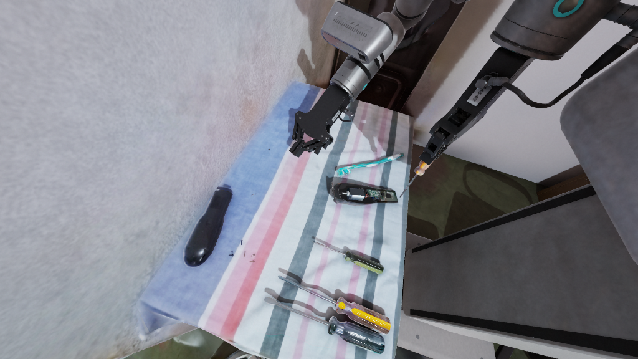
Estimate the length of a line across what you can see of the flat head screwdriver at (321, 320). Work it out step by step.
Real size ≈ 18.3 cm
Edge pixels: (264, 298), (384, 346)
Size in pixels = sqrt((384 - 264)^2 + (346 - 298)^2) = 129 px
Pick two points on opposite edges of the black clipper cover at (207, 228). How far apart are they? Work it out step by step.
Real size ≈ 4.5 cm
Edge pixels: (195, 223), (219, 234)
Size in pixels = sqrt((219 - 195)^2 + (234 - 223)^2) = 26 px
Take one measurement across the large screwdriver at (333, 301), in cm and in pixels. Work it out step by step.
Real size ≈ 18.3 cm
Edge pixels: (277, 276), (390, 328)
Size in pixels = sqrt((390 - 277)^2 + (328 - 276)^2) = 124 px
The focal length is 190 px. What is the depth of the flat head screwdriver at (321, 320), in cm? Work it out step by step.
Distance from the camera = focal length * real size / size in pixels = 190 * 18.3 / 129 = 27.0 cm
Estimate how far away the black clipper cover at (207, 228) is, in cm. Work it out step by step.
Distance from the camera = focal length * real size / size in pixels = 190 * 4.5 / 26 = 32.9 cm
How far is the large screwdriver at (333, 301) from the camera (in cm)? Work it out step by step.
Distance from the camera = focal length * real size / size in pixels = 190 * 18.3 / 124 = 28.0 cm
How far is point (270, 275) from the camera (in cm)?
31.3
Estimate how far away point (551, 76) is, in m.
0.922
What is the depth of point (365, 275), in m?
0.328
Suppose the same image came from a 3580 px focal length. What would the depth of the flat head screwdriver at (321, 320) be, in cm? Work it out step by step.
Distance from the camera = focal length * real size / size in pixels = 3580 * 18.3 / 129 = 507.9 cm
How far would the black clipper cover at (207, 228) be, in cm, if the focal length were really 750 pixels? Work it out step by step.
Distance from the camera = focal length * real size / size in pixels = 750 * 4.5 / 26 = 129.8 cm
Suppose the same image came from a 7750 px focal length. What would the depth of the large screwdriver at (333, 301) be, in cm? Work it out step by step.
Distance from the camera = focal length * real size / size in pixels = 7750 * 18.3 / 124 = 1143.8 cm
